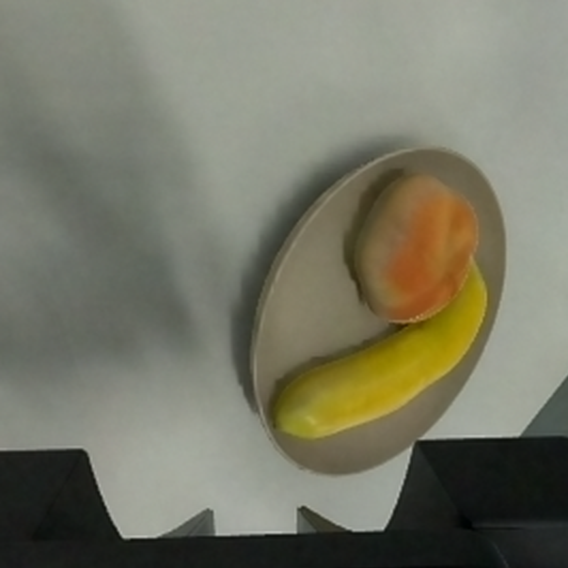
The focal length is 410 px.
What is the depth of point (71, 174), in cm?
17.4
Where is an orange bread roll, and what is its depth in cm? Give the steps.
Position in the image: (417, 233)
Edge pixels: (381, 317), (447, 186)
Size in the image = √((447 - 381)² + (317 - 186)²) = 147 px
True size ≈ 8.8 cm
Depth = focal length × true size / size in the image = 410 × 8.8 / 147 = 24.5 cm
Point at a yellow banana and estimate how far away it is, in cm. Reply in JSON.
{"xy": [376, 374], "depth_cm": 26.1}
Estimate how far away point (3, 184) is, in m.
0.163
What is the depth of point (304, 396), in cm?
24.0
